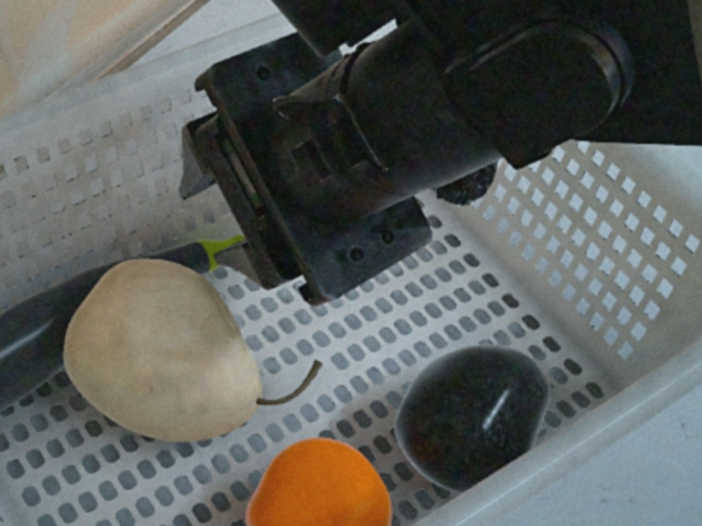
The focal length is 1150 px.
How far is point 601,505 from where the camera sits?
0.52 m

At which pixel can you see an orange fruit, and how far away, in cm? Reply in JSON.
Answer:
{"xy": [310, 517], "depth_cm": 45.6}

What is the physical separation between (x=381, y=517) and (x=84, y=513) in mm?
131

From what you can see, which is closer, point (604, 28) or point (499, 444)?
point (604, 28)

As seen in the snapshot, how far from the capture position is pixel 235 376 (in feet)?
1.62

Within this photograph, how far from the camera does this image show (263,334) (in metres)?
0.57

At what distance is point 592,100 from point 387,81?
9.1cm

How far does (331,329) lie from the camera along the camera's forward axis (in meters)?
0.57

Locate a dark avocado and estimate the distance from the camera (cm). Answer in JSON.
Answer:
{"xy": [495, 417], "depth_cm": 47.7}

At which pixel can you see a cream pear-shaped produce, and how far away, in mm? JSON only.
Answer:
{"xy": [132, 331], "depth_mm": 476}

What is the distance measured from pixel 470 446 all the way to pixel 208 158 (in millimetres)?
158

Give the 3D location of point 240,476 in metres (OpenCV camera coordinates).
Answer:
(-0.049, 0.094, 0.512)

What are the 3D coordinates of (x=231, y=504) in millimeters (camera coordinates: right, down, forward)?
(-52, 105, 504)

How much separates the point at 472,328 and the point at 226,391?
14.6cm

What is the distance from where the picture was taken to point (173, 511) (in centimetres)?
50.0

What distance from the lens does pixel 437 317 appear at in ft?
1.92

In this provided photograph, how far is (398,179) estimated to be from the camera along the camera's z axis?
403mm

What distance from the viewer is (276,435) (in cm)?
53.4

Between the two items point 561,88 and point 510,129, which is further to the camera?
point 510,129

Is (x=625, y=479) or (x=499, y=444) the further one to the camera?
(x=625, y=479)
